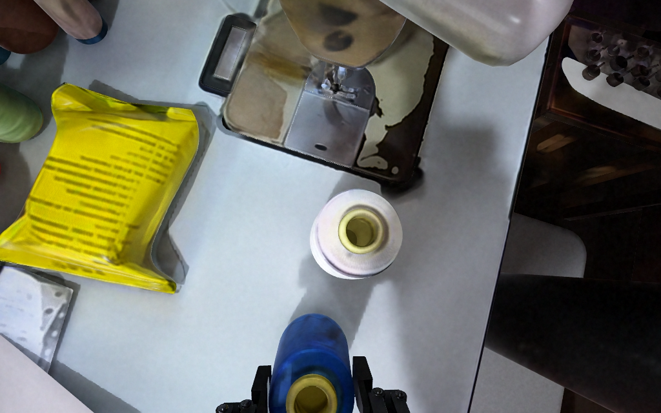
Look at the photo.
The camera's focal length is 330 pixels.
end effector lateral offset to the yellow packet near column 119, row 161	Left by 13.7 centimeters
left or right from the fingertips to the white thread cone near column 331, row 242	Right
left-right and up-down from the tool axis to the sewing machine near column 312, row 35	Right by 0.2 centimeters / up by 19.2 centimeters
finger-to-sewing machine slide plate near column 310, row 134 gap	19.4 centimeters
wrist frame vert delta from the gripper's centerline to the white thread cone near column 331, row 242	Up by 7.4 centimeters
